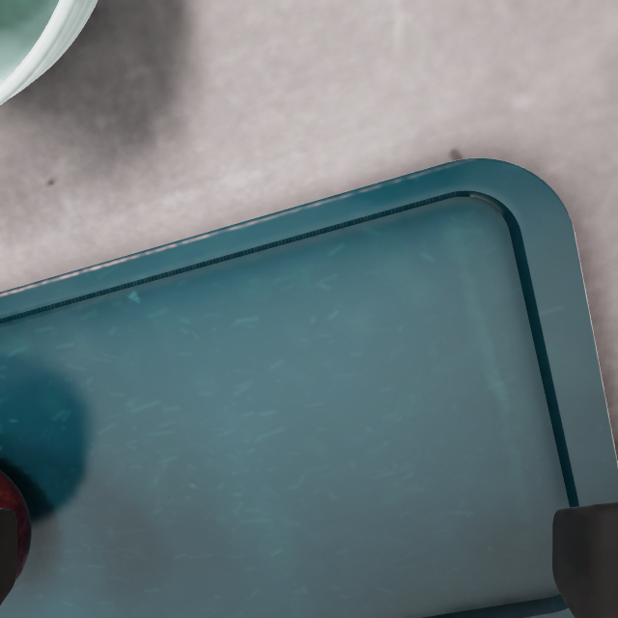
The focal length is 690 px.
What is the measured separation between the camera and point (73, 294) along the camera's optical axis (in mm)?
207

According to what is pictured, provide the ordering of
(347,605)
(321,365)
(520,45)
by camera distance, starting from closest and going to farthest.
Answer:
1. (520,45)
2. (321,365)
3. (347,605)

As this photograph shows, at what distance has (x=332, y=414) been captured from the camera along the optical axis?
8.61 inches

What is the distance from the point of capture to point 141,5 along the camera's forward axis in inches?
7.35

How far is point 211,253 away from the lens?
198 millimetres

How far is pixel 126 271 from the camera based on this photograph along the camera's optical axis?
20.3cm

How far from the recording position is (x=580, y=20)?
0.18 metres

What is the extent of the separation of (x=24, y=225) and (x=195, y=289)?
0.189ft

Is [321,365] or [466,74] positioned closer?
[466,74]

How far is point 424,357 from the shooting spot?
0.21 m

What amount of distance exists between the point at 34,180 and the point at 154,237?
0.130ft

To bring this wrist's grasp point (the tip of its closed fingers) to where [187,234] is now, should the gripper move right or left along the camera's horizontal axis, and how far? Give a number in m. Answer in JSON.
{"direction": "left", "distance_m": 0.033}

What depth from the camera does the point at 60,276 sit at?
8.08 inches

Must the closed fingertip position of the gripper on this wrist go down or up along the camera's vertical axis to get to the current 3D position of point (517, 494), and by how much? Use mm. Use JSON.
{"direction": "down", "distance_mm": 27}

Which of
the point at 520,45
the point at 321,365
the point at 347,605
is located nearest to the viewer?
the point at 520,45

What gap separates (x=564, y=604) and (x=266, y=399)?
0.12 metres

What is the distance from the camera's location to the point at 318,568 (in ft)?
0.79

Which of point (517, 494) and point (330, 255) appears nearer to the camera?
point (330, 255)

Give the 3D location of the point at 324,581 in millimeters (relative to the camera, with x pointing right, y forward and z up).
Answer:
(6, 243, -97)

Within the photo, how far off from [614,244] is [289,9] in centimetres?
11.2

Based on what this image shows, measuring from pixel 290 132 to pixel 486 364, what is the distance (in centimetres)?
9.0

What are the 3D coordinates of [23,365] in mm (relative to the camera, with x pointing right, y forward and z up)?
(-93, 224, -18)

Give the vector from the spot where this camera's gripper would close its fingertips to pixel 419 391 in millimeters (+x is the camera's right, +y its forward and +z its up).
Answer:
(38, 113, 8)

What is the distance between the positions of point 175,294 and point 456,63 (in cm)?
10.4

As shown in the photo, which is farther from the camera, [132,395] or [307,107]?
[132,395]

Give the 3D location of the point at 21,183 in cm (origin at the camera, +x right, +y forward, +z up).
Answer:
(-8.7, 20.8, 3.8)

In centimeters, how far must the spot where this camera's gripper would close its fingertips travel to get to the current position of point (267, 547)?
15.0
